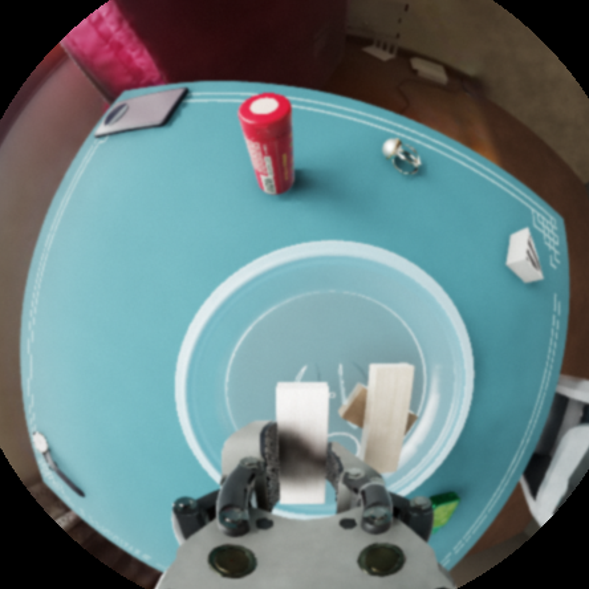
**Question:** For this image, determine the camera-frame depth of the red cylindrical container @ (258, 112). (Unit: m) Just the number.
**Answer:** 0.11

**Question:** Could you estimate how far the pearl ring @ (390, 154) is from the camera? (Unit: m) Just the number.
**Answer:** 0.18

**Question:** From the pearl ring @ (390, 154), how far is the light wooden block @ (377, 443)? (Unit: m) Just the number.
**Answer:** 0.25

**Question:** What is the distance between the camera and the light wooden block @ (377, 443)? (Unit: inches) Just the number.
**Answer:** 6

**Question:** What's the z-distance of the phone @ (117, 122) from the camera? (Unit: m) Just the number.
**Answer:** 0.21

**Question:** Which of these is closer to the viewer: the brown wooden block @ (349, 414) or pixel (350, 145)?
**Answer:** brown wooden block @ (349, 414)

